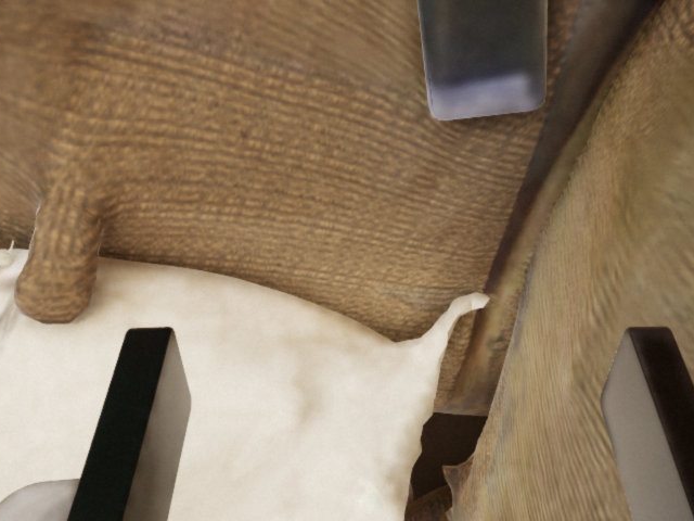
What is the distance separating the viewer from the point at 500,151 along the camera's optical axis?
0.873 ft

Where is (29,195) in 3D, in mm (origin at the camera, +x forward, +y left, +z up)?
(276, 117, 24)

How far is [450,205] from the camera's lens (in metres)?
0.294

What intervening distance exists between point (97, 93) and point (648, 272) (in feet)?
0.633

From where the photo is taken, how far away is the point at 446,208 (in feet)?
0.971

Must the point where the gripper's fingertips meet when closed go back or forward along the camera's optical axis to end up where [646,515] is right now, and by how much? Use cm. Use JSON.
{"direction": "back", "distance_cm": 2.3}

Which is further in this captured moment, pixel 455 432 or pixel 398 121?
pixel 455 432

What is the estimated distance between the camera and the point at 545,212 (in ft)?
0.988

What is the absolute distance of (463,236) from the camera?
308mm

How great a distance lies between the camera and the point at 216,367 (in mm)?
288

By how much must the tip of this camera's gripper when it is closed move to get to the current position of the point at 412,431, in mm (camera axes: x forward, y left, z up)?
(201, -21, -66)

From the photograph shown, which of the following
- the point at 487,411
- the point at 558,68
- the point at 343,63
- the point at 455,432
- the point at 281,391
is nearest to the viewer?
the point at 558,68

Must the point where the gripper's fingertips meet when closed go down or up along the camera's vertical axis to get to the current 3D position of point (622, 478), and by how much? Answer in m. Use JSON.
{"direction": "down", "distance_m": 0.024}

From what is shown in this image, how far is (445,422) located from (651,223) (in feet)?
1.668

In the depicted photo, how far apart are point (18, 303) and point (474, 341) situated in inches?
8.29

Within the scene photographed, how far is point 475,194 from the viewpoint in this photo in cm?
28.8

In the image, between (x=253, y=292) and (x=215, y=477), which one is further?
(x=253, y=292)

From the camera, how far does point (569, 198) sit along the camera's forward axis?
27.8 centimetres

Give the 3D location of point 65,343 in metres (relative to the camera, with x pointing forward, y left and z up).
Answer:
(0.268, 0.101, -0.030)

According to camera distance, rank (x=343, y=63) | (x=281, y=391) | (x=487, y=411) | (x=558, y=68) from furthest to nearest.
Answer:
(x=487, y=411), (x=281, y=391), (x=343, y=63), (x=558, y=68)

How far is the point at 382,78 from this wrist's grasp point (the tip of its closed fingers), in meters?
0.154

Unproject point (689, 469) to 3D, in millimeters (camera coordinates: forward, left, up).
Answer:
(99, -46, -28)

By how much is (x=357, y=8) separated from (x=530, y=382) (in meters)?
0.157

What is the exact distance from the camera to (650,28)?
0.234 m

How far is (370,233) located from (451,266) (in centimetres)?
4.2

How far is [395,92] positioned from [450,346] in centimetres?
14.5

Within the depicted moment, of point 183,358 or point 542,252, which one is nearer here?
point 183,358
